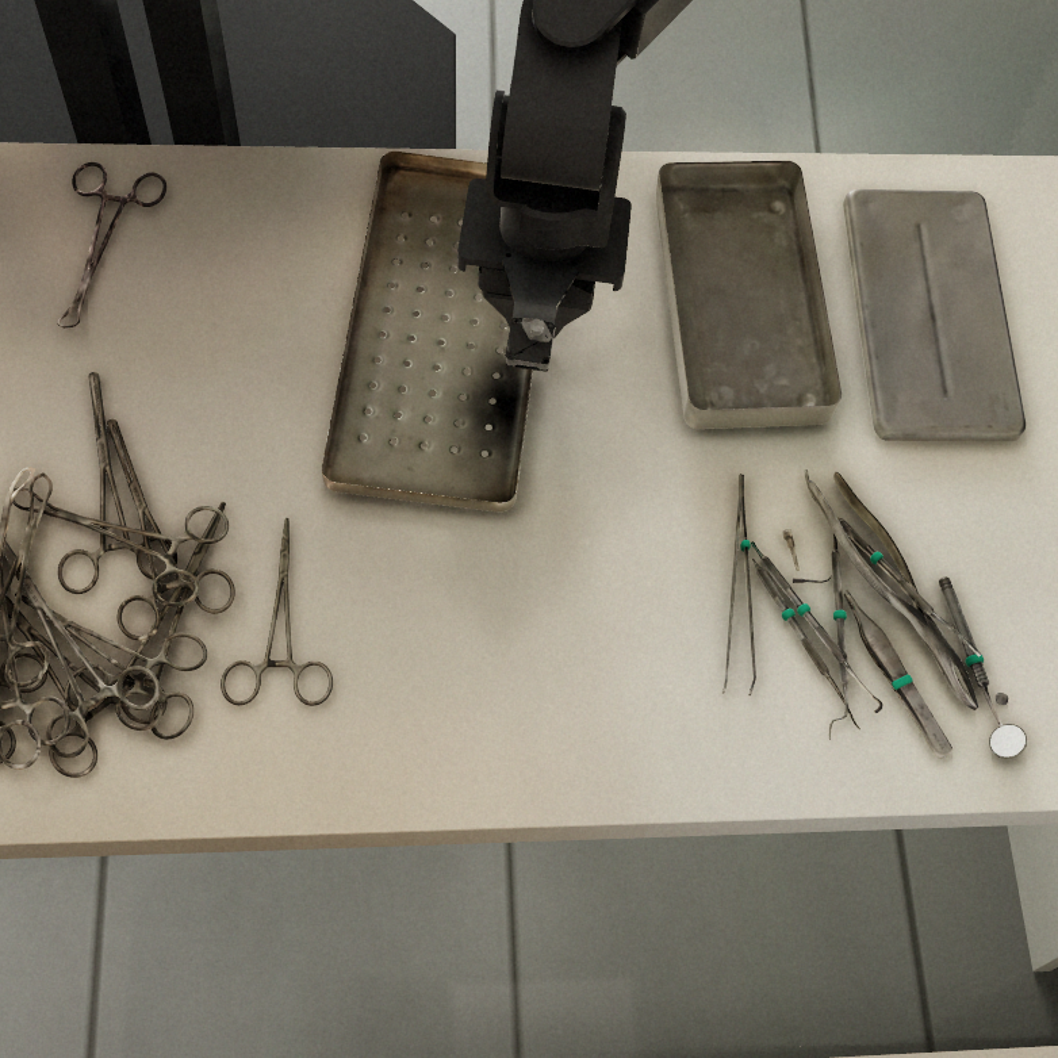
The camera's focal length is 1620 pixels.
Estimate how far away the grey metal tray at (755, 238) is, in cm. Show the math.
Real span: about 10.8 cm
Edge pixels: (669, 303), (822, 283)
Apparent span = sqrt((822 - 669)^2 + (303 - 283)^2) = 154 px
Distance from the camera = focal length * real span / apparent span = 1620 * 10.8 / 154 = 113.6 cm
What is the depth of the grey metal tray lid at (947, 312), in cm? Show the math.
Real span: about 10.6 cm
Edge pixels: (859, 325), (1005, 305)
Apparent span = sqrt((1005 - 859)^2 + (325 - 305)^2) = 147 px
Distance from the camera = focal length * real span / apparent span = 1620 * 10.6 / 147 = 116.8 cm
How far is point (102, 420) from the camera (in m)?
1.038
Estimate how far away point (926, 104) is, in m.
2.212
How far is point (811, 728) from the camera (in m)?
0.991
